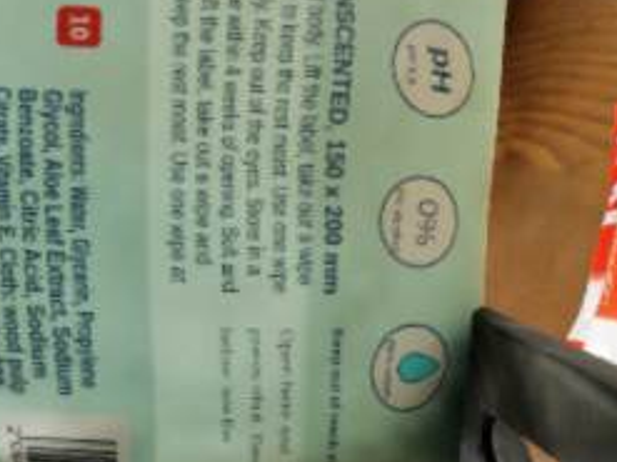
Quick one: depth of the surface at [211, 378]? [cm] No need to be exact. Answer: 7 cm
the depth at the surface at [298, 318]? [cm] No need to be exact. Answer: 7 cm
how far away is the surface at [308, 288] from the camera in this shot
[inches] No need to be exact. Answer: 3 in
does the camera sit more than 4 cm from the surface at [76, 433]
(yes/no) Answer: yes
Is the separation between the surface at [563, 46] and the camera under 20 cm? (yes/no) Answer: no
